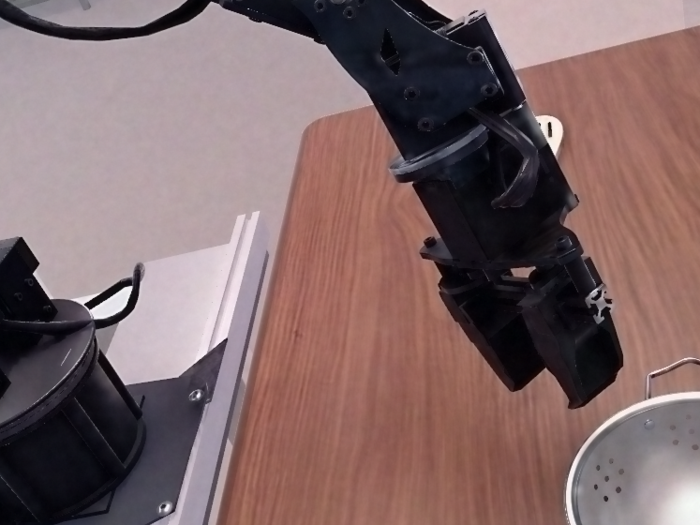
I need the depth offset of the point at (350, 281) relative to the point at (88, 442), please. I need it in mm. Tell me briefly.
=> I'd say 79 mm.
If I'm looking through this camera, how far away is the point at (383, 489) (mm)? Tell me briefly.
=> I'd say 411 mm.
Distance of the point at (595, 307) from the lens (mm)? Tell me briefly.
=> It's about 296 mm away.
What distance is there between the point at (603, 89) and the point at (357, 400) (mm)? Tell me briefly.
=> Roughly 325 mm in a straight line.
How far from the camera would you say the point at (288, 475) is (mm)? Tell me briefly.
=> The camera is 437 mm from the point at (288, 475).
So which is further, the point at (357, 400) or the point at (603, 89)? Tell me briefly.
=> The point at (603, 89) is more distant.
need distance the point at (88, 442) to the point at (350, 281)
I need it in mm. Tell me briefly.
=> About 178 mm apart.
Using depth, how far is the point at (595, 307) from the point at (383, 489) (mm)? Tell me briefly.
=> It comes to 161 mm.
